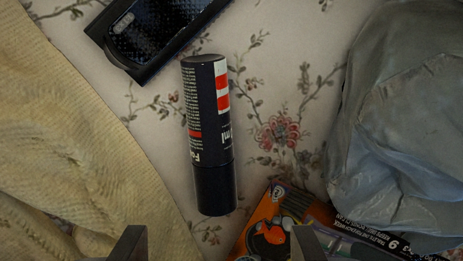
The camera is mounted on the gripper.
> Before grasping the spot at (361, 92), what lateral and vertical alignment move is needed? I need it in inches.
3.6 inches to the right and 1.9 inches up
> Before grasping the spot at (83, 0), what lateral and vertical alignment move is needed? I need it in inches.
4.1 inches to the left and 4.4 inches up
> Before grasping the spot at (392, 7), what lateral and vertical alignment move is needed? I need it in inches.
4.7 inches to the right and 4.2 inches up
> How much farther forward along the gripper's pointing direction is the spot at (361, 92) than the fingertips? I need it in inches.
6.7 inches
